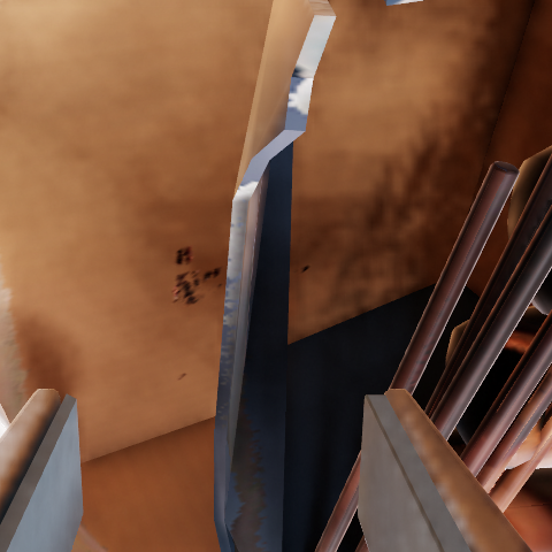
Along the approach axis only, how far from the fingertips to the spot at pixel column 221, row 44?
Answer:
Depth-wise, along the approach, the spot at pixel column 221, row 44 lies in front of the fingers by 15.3 cm.
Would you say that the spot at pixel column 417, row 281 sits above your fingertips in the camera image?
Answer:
Yes.
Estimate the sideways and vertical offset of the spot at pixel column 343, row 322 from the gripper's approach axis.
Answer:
To center the spot at pixel column 343, row 322 on the tool axis, the gripper moves 6.4 cm to the right and 6.0 cm down.
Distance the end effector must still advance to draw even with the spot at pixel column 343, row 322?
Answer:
Measured along the approach axis, the fingertips are short of the spot at pixel column 343, row 322 by 23.7 cm.
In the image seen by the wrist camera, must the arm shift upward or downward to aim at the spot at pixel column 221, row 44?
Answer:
In the camera picture, the jaws need to travel toward the spot at pixel column 221, row 44 by going up.
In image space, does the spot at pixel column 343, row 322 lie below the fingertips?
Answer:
No.
